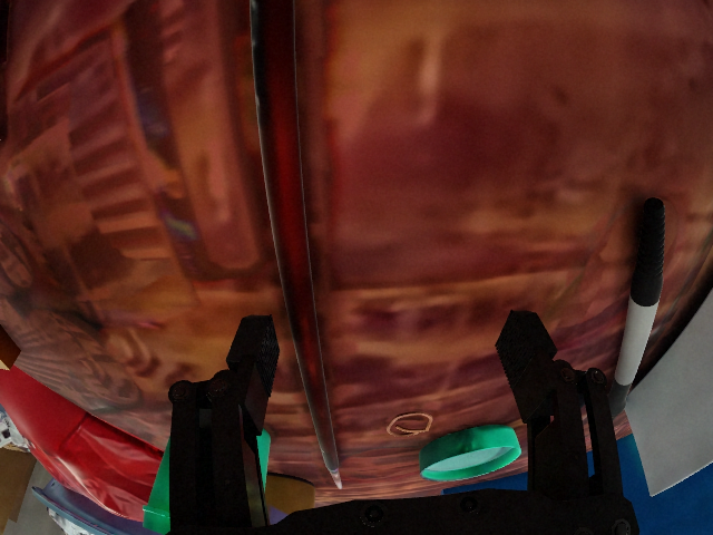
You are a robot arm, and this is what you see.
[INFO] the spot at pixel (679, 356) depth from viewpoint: 10.2 centimeters
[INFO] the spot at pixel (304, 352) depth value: 9.6 centimeters
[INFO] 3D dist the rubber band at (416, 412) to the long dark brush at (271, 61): 14.7 centimeters
